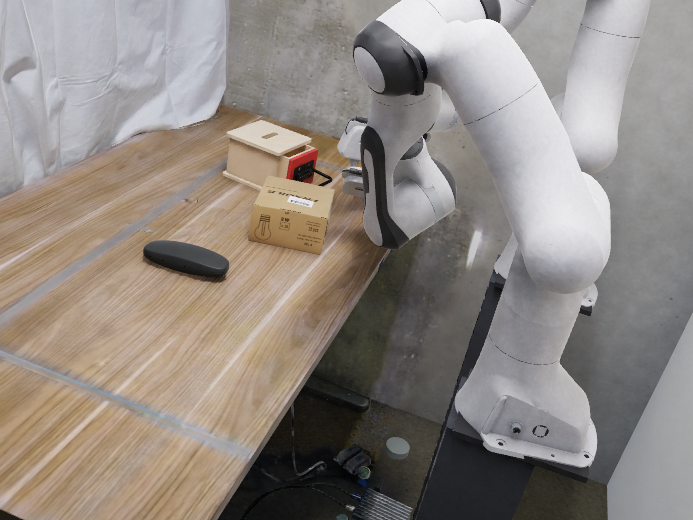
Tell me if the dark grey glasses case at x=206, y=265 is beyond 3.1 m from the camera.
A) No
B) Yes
A
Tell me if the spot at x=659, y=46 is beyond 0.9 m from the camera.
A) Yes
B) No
A
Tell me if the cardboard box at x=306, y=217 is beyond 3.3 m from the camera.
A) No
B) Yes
A
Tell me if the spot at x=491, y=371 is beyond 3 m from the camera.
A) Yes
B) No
B
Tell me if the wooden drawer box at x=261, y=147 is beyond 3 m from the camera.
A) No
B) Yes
A
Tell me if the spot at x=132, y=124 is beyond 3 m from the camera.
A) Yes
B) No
B
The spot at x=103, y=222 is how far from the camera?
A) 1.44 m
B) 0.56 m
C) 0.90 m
A
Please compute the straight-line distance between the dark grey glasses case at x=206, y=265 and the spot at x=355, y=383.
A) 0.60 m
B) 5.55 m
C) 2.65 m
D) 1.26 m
D
